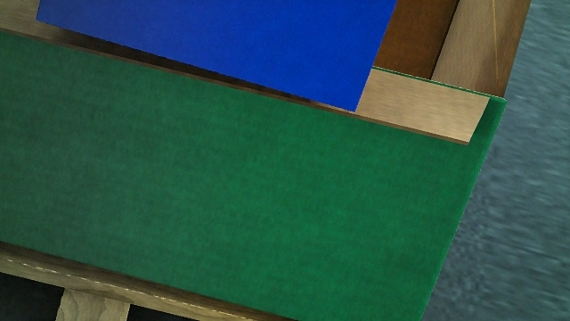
Q: How far is the surface at 204,200 from me, looking through this camera in metres?
A: 0.605 meters
Q: How far is the surface at 411,243 located from the surface at 204,200 in metres?
A: 0.078 meters
Q: Which of these is closer to the viewer: the surface at 305,52 or the surface at 141,135?
A: the surface at 305,52
Q: farther from camera: the surface at 354,132 or the surface at 370,23?
A: the surface at 354,132
